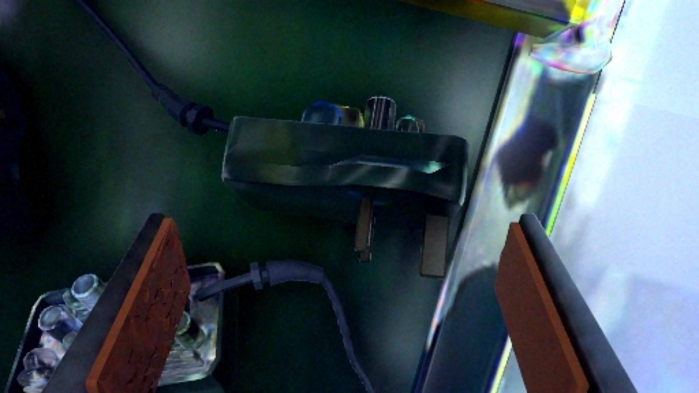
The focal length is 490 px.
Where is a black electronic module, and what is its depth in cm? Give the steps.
Position in the image: (270, 157)
Edges: (226, 142), (463, 201)
Apparent size = sqrt((463 - 226)^2 + (201 - 142)^2) = 244 px
Actual size: about 7.1 cm
Depth = focal length * actual size / apparent size = 490 * 7.1 / 244 = 14.3 cm
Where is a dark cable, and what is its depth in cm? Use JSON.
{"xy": [290, 268], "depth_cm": 17.7}
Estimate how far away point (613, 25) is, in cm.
16.5
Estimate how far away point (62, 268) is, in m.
0.210
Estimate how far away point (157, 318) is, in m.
0.114
